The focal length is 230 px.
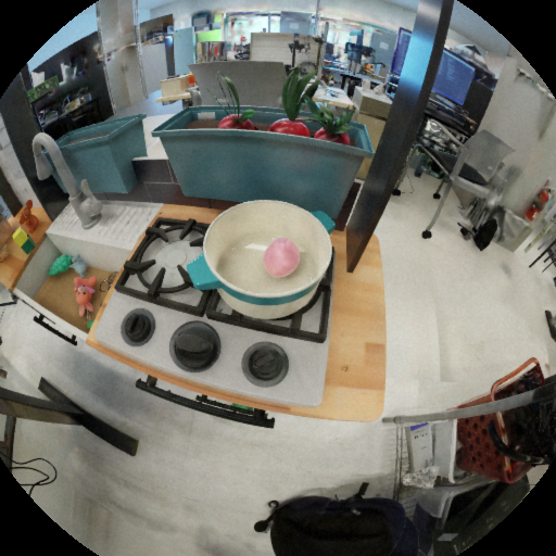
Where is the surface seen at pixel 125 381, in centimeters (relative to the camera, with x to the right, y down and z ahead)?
(-59.0, 40.1, 68.0)

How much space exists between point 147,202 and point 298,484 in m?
0.915

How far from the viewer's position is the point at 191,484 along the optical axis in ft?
1.660

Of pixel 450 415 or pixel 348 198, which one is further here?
pixel 450 415

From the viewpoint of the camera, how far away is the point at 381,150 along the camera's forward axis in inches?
8.52

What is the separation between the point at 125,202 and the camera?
379 mm

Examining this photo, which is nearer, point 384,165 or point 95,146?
point 384,165

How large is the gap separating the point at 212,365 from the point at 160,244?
19.6 cm

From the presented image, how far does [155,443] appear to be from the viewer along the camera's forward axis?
1.878 feet

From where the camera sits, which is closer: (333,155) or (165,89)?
(333,155)

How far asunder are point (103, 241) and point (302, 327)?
0.367 meters

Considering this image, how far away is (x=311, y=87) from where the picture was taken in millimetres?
175

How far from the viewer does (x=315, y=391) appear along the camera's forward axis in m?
0.213

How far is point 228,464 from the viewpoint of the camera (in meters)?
0.569

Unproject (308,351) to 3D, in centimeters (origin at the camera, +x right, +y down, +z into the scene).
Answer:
(3.4, 8.0, 23.7)

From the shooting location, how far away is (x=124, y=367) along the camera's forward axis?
70.9 cm

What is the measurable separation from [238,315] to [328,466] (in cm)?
72.9
